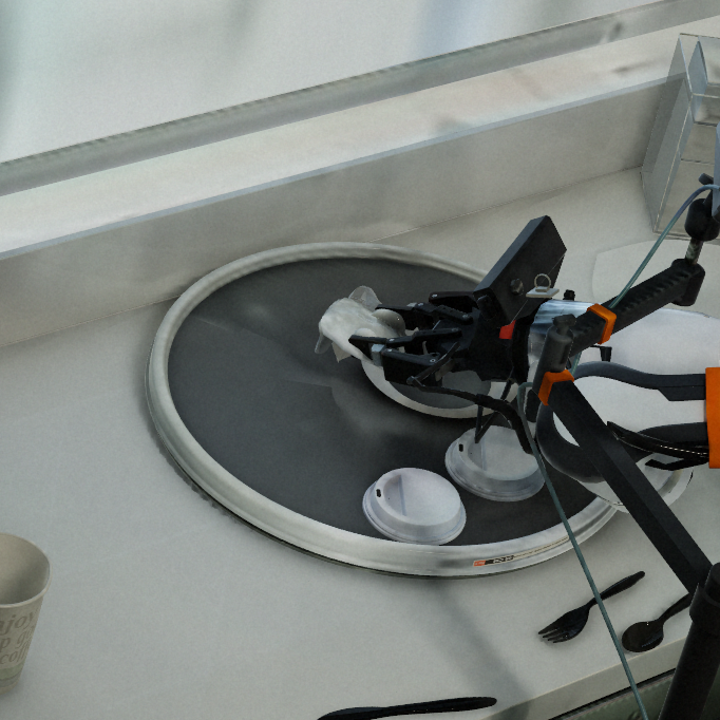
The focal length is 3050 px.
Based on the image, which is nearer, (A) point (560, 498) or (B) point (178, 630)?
(B) point (178, 630)

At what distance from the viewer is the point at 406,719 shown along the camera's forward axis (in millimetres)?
2506

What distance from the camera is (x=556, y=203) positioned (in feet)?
10.33

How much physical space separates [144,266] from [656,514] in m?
0.73

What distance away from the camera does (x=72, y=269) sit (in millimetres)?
2797

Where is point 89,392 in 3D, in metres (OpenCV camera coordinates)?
(-0.246, 0.029, 2.771)

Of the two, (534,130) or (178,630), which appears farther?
(534,130)

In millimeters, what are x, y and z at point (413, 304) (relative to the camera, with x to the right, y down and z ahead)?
(48, -50, 2774)

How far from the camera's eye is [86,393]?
9.083 feet

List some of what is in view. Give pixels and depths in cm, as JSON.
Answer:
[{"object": "white cup lid", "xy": [411, 494], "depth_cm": 267.2}, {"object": "black plastic fork", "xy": [572, 627], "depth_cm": 262.6}, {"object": "crumpled tissue", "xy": [342, 319], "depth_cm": 274.7}, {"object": "black plastic knife", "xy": [371, 714], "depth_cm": 250.0}]

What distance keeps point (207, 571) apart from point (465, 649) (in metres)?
0.23

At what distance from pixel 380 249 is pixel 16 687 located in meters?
0.70

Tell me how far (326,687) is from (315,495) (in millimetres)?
218

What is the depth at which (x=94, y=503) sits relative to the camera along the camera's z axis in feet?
8.70

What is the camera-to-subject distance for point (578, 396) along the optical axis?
2402 millimetres

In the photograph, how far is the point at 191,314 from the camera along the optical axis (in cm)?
285.1

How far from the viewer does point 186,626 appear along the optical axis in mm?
2548

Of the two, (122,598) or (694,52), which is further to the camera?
(694,52)
